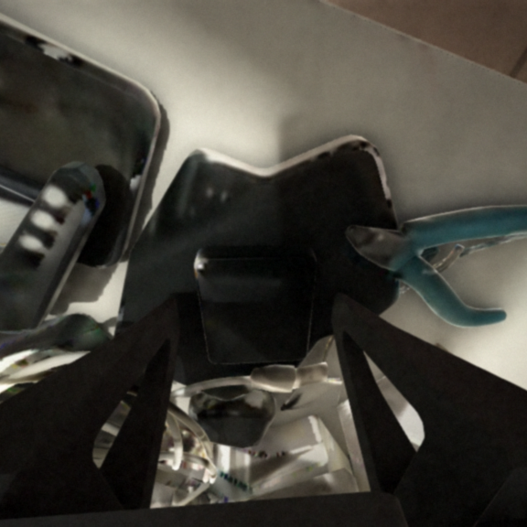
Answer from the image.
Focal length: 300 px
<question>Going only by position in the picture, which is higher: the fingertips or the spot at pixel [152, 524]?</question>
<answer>the fingertips</answer>
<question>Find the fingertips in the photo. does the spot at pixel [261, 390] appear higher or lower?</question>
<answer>lower</answer>
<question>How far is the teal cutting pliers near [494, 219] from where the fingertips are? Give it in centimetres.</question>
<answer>9.5cm</answer>
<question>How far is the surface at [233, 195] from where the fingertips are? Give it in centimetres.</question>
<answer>4.5cm</answer>
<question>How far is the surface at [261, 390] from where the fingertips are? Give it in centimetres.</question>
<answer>8.0cm</answer>
